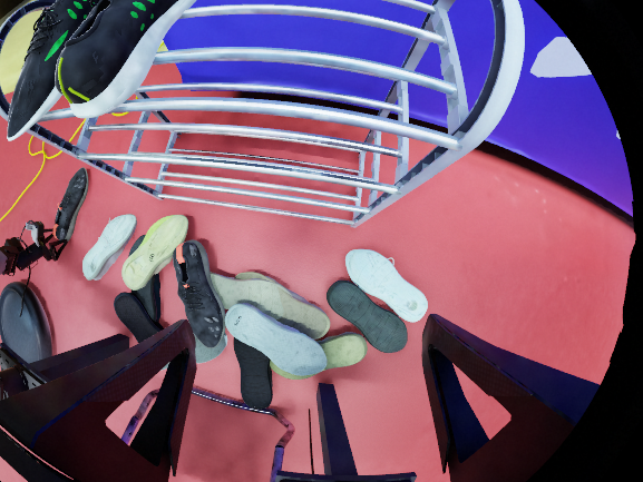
### Determine whether the grey metal shoe rack located at <496, 90> is within 0.09 meters of the end-effector fingertips.
no

### Distance and direction, both horizontal and vertical, from the gripper's aim to the point at <419, 84>? Answer in a sentence.
The sideways and vertical offset from the gripper's axis to the point at <419, 84> is 0.106 meters right and 0.118 meters up.

### How far should the end effector advance along its axis to be level with the point at <318, 110>? Answer in a sentence.
The point at <318, 110> lies ahead of the gripper tips, along the gripper axis, by 0.142 meters.

### How far is the point at <51, 117> from where the fingertips are? Answer in a sentence.
Distance from the claw tips to the point at <51, 117> is estimated at 0.365 meters.

### What lateral and vertical jog brings the TCP onto the line toward the point at <318, 110>? Answer in a sentence.
In its own frame, the gripper should go toward the point at <318, 110> by 0.010 meters right and 0.083 meters up.

### Quick check: fingertips to the point at <419, 84>, along the approach axis, how far? Answer in a sentence.
Measured along the approach axis, the fingertips are short of the point at <419, 84> by 0.171 meters.

